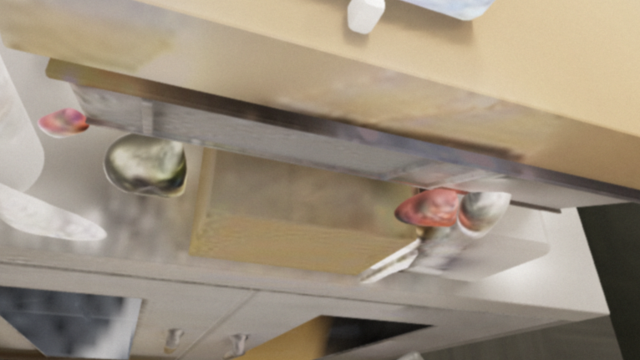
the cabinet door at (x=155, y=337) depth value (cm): 79.8
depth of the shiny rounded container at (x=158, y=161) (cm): 38.3
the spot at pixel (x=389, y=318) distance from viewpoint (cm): 63.5
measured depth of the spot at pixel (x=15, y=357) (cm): 110.0
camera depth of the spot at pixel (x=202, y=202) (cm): 38.1
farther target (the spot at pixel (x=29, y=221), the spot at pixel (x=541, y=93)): spot at pixel (x=29, y=221)
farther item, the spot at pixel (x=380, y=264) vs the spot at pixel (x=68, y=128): spot at pixel (x=380, y=264)
